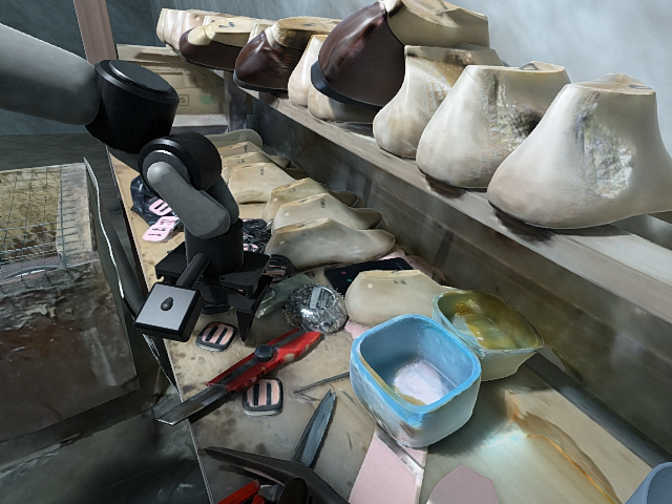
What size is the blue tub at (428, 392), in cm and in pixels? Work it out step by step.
Real size ~ 13.2 cm
Edges: (368, 329), (463, 425)
Apparent size = sqrt((463 - 368)**2 + (425 - 329)**2) = 135 px
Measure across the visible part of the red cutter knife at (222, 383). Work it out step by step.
Real size ~ 18.2 cm
Edges: (158, 421), (312, 331)
Apparent size = sqrt((312 - 158)**2 + (421 - 331)**2) = 178 px
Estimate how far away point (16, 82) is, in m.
0.236
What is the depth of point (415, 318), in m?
0.377
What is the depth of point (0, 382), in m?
0.616
